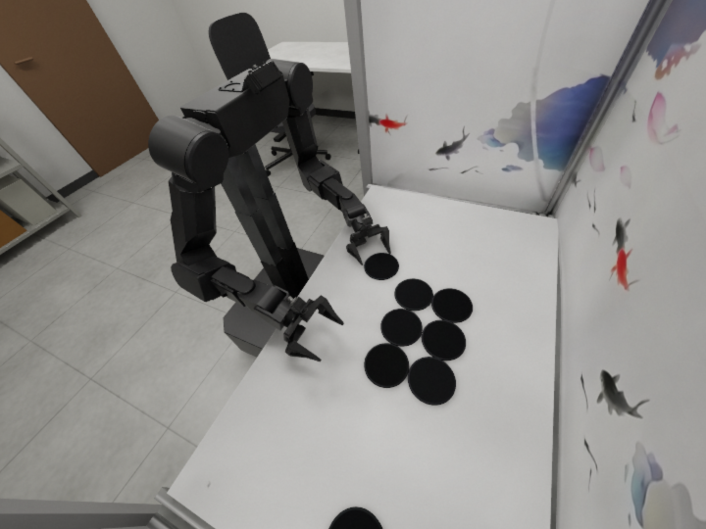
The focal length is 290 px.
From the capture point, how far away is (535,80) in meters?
0.807

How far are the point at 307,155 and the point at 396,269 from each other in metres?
0.553

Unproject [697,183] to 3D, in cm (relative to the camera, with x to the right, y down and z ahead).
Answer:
(50.3, -11.8, 41.4)

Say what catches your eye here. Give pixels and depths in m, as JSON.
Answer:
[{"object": "black coaster", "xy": [375, 262], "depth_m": 0.957}]

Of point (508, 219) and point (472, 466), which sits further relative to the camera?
point (508, 219)

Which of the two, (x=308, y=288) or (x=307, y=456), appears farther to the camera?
(x=308, y=288)

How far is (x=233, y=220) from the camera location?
237.3 centimetres

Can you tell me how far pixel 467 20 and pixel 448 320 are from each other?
0.817 meters

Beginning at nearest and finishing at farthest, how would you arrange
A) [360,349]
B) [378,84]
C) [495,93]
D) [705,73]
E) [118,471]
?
[705,73] → [360,349] → [495,93] → [378,84] → [118,471]

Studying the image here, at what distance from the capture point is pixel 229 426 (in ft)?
2.280

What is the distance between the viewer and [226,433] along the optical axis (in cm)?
68.7

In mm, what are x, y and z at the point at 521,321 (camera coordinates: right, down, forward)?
(448, 153, 774)

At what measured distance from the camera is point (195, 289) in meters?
0.802

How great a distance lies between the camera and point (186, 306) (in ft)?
6.148

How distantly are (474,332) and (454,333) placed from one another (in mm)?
52

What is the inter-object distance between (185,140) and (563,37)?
938mm

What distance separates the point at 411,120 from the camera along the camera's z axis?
1041mm

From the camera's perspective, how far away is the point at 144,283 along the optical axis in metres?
2.039
